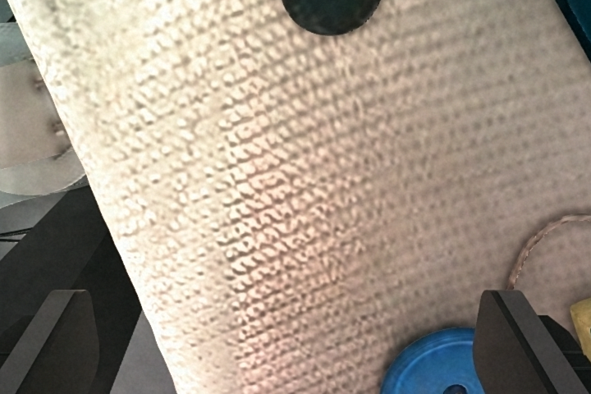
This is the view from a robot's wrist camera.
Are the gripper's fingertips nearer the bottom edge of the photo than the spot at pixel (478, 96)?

Yes.

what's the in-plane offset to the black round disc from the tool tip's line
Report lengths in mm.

Right 24 mm / up 42 mm.

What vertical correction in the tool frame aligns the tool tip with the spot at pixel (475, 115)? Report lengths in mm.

Down 24 mm.

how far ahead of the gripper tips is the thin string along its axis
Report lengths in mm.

197 mm.

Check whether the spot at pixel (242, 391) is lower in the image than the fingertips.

Yes.

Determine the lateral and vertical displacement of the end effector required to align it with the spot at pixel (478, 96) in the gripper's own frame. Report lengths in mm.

Right 118 mm / down 12 mm.

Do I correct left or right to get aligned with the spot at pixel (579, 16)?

Right.

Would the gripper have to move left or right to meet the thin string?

Right.

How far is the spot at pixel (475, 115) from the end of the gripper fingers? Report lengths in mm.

244 mm.

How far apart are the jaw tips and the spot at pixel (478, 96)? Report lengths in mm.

245 mm.

